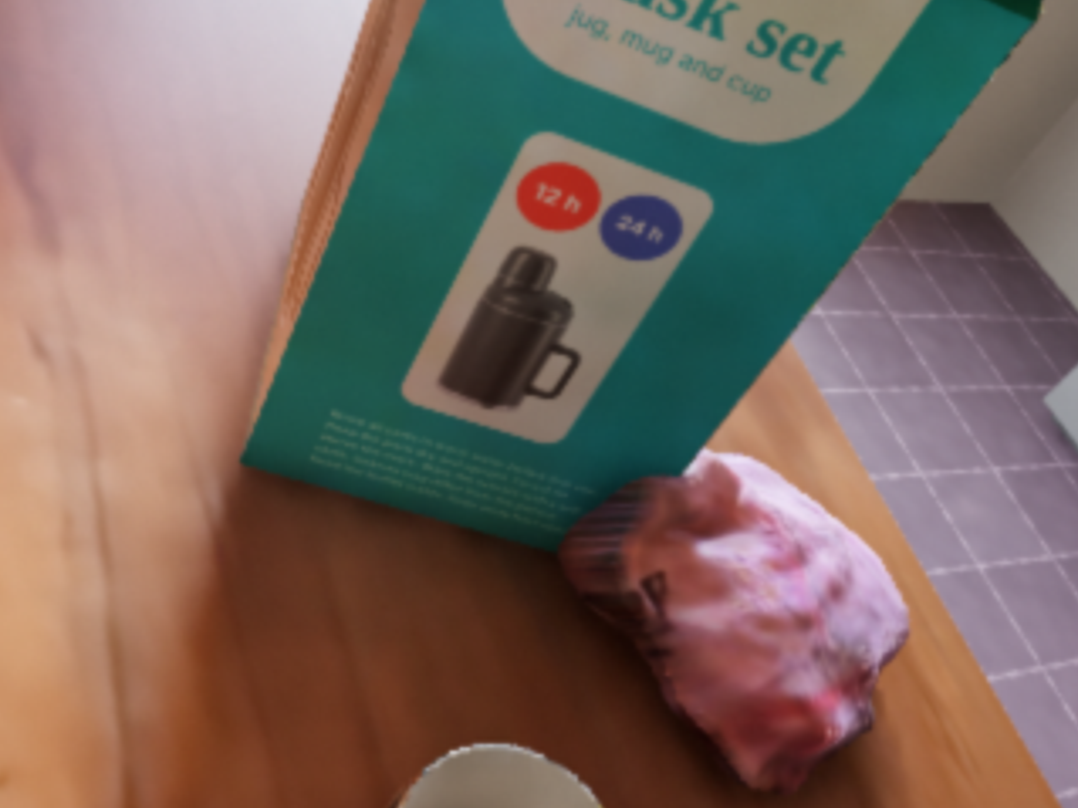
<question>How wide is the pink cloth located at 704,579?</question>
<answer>5.0 inches</answer>
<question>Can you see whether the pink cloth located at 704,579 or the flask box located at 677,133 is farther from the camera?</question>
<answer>The pink cloth</answer>
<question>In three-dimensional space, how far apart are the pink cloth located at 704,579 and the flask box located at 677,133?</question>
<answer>6.9 inches</answer>
